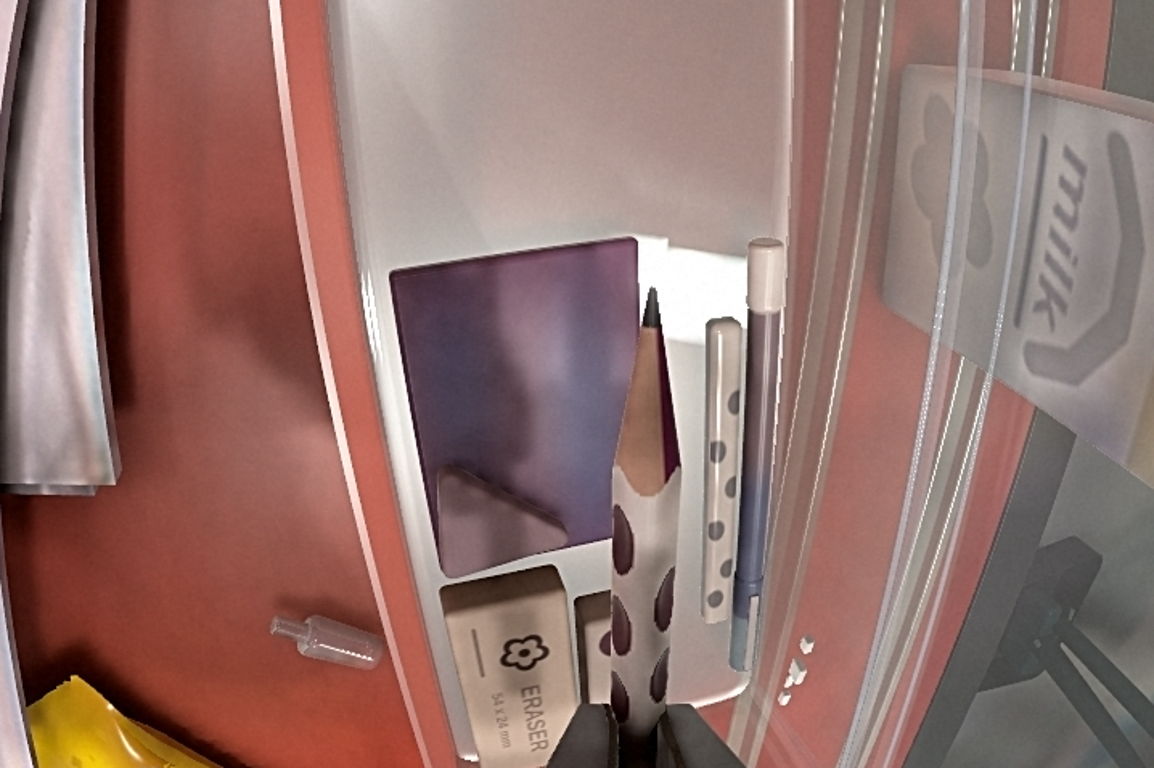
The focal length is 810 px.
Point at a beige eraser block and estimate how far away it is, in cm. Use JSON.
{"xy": [529, 625], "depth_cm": 15.1}
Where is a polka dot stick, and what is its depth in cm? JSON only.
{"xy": [720, 373], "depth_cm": 14.5}
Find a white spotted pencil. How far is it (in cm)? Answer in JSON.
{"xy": [651, 527], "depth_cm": 8.6}
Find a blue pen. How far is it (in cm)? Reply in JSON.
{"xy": [756, 410], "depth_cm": 15.0}
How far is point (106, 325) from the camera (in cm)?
11.6
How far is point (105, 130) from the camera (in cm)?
10.4
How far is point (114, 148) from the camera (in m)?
0.105
